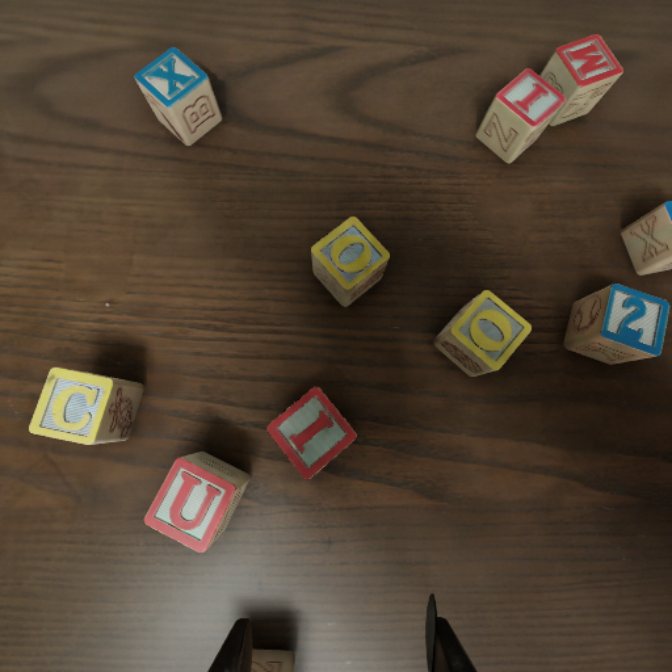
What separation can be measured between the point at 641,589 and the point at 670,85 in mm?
309

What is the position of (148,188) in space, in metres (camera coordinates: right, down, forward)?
(-0.113, -0.089, 0.223)

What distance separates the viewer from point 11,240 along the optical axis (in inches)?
8.44

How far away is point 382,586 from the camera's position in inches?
7.10

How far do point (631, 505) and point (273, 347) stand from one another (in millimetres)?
204

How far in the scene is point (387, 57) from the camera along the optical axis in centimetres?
24.8

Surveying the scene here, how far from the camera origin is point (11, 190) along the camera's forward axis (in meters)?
0.221

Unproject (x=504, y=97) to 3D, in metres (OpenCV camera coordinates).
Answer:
(0.094, -0.133, 0.206)

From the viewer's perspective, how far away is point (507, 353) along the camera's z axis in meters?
0.175

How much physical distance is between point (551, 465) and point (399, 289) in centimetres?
12.3

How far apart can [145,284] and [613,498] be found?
0.909ft

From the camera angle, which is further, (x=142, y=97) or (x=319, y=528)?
(x=142, y=97)

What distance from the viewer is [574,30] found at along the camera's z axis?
256mm

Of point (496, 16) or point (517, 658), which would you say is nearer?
point (517, 658)

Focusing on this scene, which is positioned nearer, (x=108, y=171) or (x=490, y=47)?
(x=108, y=171)

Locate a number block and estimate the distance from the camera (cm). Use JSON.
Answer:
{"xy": [610, 311], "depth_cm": 18.1}

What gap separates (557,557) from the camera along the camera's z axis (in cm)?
18.5

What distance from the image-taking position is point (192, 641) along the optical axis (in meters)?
0.174
